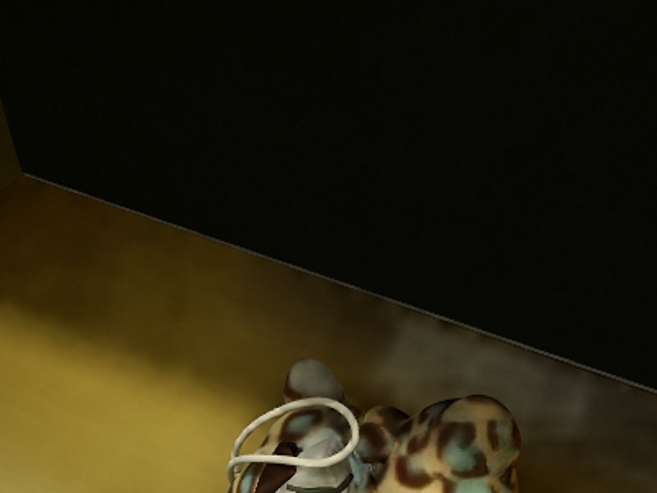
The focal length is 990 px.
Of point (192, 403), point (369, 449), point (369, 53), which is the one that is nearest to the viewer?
point (369, 449)

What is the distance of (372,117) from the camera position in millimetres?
227

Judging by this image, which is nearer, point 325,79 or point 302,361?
point 302,361

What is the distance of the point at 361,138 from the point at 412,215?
2.3 centimetres

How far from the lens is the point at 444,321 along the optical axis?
256 mm

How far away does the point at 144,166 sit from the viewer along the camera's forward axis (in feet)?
0.911

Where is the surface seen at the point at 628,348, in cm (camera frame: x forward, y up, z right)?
(23.2, -2.4, 7.1)

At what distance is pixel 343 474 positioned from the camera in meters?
0.182

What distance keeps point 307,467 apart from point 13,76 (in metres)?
0.163

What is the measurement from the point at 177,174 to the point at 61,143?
0.042 meters

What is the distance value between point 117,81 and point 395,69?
8.4 cm

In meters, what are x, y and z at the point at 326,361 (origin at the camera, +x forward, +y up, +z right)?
(0.246, -0.029, 0.000)

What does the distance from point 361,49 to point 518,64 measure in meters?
0.036

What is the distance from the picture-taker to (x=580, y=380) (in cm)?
23.9

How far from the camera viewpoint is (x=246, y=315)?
0.259 meters

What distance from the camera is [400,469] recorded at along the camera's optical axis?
0.183m

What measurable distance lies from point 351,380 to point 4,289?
3.95 inches

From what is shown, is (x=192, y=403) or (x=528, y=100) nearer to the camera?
(x=528, y=100)

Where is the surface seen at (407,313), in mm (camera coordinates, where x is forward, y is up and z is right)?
(258, -18, 21)

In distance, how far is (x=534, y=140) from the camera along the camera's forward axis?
0.687 ft

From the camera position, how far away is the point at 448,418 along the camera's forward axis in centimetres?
17.6

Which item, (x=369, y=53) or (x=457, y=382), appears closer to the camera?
(x=369, y=53)

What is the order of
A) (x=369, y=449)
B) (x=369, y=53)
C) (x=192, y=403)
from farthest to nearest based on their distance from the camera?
(x=192, y=403)
(x=369, y=53)
(x=369, y=449)
